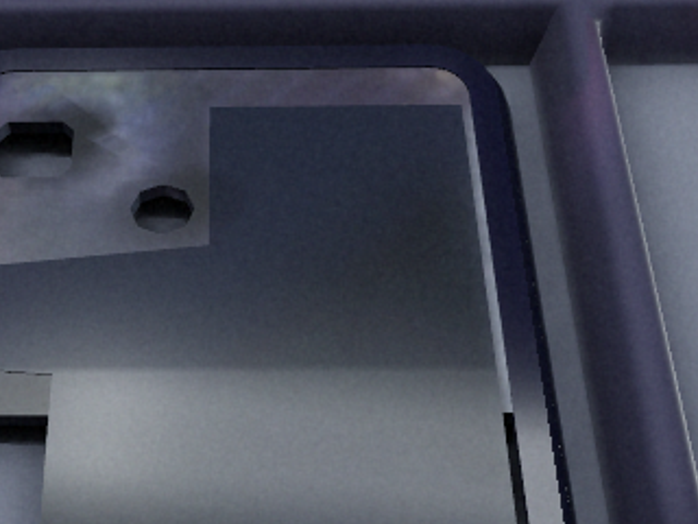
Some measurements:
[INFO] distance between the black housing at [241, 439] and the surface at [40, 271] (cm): 3.1
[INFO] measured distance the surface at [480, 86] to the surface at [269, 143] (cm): 2.8
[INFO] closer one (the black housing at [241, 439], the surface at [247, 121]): black housing at [241, 439]
